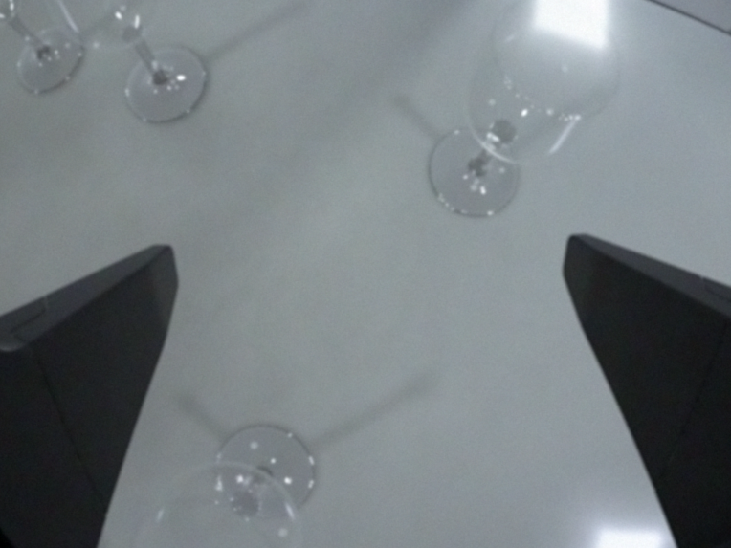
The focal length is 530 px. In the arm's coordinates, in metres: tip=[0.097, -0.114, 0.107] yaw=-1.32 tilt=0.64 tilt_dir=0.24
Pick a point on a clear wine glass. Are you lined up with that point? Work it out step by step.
Clear wine glass: at (199, 545)
Going straight down, the gripper lands at: (355, 311)
Offset right in the image ≈ -0.069 m
Offset up in the image ≈ -0.106 m
Image right, in the arm's axes = (cos(yaw), sin(yaw)) = (cos(-1.32), sin(-1.32)) = (0.248, -0.969)
Image up, in the arm's axes = (-sin(yaw), cos(yaw)) = (0.969, 0.248)
Move = offset right * image right + offset up * image up = -0.069 * (0.248, -0.969) + (-0.106) * (0.969, 0.248) = (-0.120, 0.041) m
Target = tip + move = (0.097, -0.114) + (-0.120, 0.041) = (-0.023, -0.073) m
Length of the move = sqrt((-0.120)^2 + 0.041^2) = 0.127 m
Lined up (within 0.02 m)? 0.127 >= 0.02, so no
